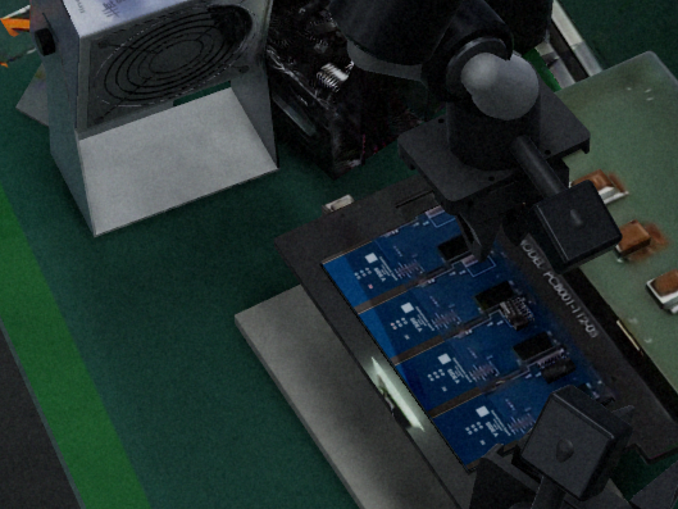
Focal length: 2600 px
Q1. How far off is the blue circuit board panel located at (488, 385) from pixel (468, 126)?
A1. 0.19 meters

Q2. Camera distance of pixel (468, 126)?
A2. 1.53 meters

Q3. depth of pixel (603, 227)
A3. 1.51 meters

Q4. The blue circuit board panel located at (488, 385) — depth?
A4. 1.63 meters

